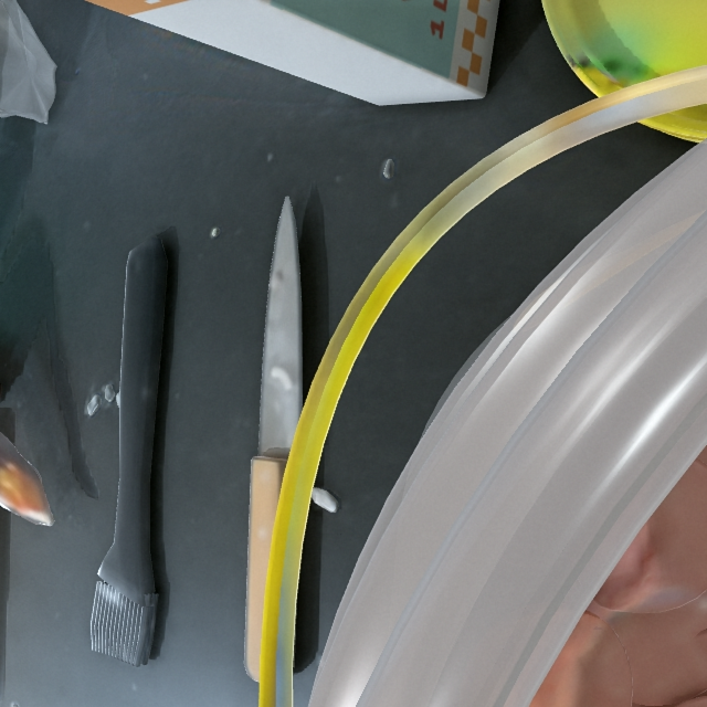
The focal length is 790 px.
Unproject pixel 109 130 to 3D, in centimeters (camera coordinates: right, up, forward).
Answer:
(-17.5, 15.9, 56.5)

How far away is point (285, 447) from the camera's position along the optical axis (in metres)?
0.401

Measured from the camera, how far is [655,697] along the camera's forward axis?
142mm

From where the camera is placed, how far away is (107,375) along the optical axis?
550 millimetres

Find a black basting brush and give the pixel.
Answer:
(133,616)

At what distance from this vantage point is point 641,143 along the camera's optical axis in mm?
290

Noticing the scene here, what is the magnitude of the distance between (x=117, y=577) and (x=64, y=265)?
0.244m

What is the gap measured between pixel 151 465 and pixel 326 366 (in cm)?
38.9

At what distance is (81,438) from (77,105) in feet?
0.828

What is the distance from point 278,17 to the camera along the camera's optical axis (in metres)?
0.263

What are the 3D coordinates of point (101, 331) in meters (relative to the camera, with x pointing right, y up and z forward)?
(-0.179, 0.015, 0.559)

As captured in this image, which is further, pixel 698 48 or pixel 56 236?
pixel 56 236

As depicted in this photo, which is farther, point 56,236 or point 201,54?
point 56,236

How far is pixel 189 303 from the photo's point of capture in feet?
1.593

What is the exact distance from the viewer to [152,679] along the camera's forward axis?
492 mm

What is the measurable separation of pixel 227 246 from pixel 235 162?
0.161 feet

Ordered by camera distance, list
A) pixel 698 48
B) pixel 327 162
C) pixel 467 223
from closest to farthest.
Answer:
1. pixel 698 48
2. pixel 467 223
3. pixel 327 162

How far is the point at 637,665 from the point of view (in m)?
0.142
